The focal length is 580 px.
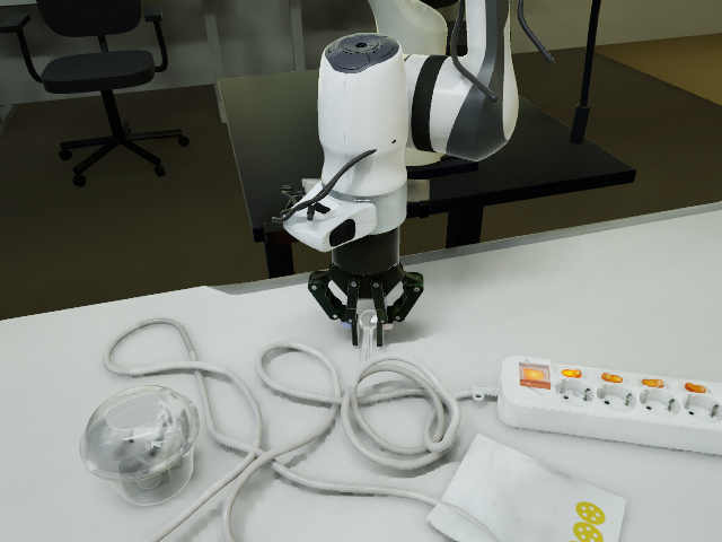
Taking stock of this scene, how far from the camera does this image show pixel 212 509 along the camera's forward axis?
0.541 metres

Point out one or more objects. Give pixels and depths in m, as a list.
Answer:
- white napkin (509, 484): 0.548 m
- white power strip (520, 385): 0.607 m
- coiled power cable (239, 470): 0.532 m

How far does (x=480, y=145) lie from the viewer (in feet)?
1.858

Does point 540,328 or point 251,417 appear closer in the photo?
point 251,417

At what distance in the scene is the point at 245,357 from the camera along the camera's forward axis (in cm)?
70.8

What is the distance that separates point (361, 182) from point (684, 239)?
24.53 inches

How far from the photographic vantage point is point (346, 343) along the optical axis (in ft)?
2.377

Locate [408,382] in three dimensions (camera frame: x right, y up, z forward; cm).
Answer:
(5.6, -12.9, 66.9)

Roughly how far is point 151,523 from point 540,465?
0.373 meters

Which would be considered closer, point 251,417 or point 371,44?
point 371,44

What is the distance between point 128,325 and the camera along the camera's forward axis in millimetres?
762

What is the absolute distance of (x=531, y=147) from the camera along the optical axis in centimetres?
108.7

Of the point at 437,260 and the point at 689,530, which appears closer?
the point at 689,530

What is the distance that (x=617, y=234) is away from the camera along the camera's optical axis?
0.923m

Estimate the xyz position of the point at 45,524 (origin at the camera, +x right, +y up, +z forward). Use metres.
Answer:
(-0.292, -0.234, 0.532)

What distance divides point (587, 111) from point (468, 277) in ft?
1.500

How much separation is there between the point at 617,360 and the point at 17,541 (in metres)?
0.656

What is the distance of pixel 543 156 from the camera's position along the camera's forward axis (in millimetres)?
1053
